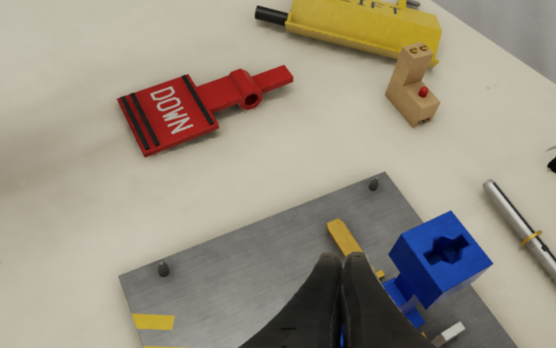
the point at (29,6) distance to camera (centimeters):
46.6
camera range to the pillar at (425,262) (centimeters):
21.2
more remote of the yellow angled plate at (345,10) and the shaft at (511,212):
yellow angled plate
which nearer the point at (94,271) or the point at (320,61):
point at (94,271)
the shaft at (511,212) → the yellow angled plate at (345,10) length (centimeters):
27.6
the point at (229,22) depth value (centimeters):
48.5
